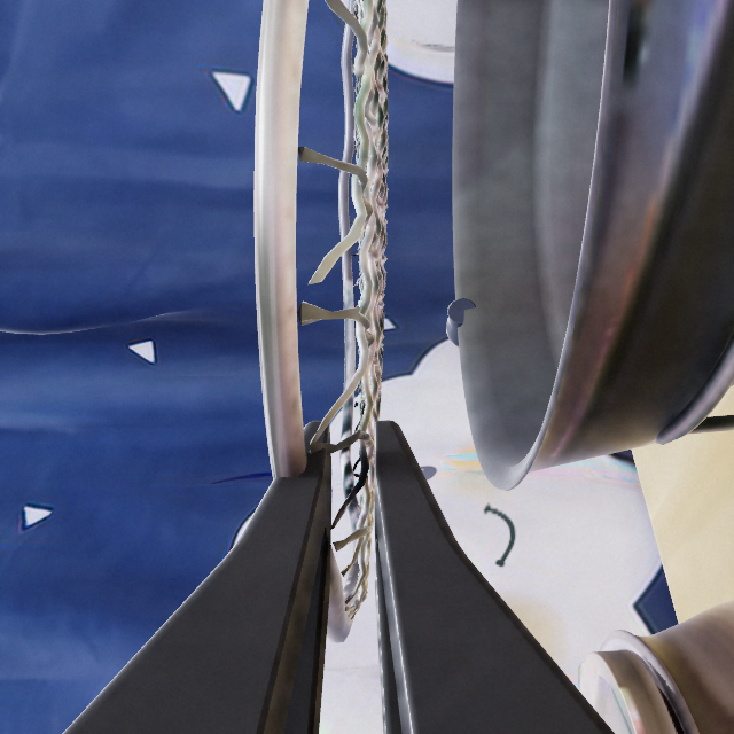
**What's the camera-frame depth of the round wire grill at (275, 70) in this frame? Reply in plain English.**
It's about 2.9 in away.

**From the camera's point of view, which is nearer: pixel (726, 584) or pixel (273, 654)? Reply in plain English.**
I'd say pixel (273, 654).

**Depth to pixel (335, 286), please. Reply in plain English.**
It's about 22.1 in away.

